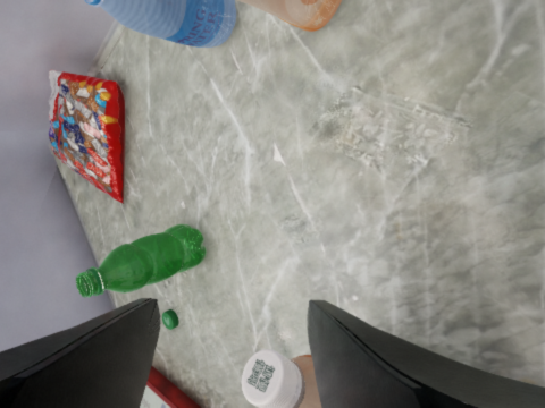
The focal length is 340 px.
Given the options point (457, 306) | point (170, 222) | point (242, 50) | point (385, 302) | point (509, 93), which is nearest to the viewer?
point (509, 93)

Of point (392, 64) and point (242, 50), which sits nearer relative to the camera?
point (392, 64)

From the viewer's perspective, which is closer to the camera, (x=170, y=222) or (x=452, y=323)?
(x=452, y=323)

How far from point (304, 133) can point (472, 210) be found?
0.507 ft

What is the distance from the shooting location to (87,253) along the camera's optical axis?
2.266ft

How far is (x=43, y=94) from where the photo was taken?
24.07 inches

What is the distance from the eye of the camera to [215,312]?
47.4 centimetres

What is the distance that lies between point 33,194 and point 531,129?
0.777 meters

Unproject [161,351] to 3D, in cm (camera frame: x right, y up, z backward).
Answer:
(-19.4, -25.9, -58.6)

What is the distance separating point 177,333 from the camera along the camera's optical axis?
543 millimetres

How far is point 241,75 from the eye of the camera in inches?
14.33

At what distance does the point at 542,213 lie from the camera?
24.2cm

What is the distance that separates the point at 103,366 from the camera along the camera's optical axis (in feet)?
0.235

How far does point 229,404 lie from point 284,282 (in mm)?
243

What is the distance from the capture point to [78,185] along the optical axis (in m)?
0.649

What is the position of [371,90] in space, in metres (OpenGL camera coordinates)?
(0.081, 0.094, -0.289)

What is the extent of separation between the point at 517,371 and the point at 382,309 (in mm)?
102
